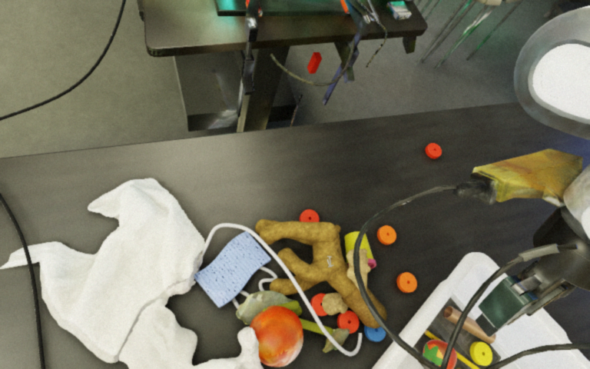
The estimated depth of point x=81, y=223 from the camera is 50.5 cm.
Relative to the camera, the white cloth near x=139, y=250 sits at a depth of 49.3 cm.
The black cable near x=39, y=329 is at a depth of 43.4 cm.
Between the blue sponge near x=223, y=287 and point x=588, y=231, the one closer to the camera is point x=588, y=231.
The yellow disc near x=476, y=347 lies at roughly 53.1 cm from the camera.
The real-world distance between the white cord near x=309, y=308 and the black cable near x=39, y=329 is approximately 35.6 cm.
Of the pair point x=62, y=241 and point x=250, y=170, the one farther out is point x=250, y=170.
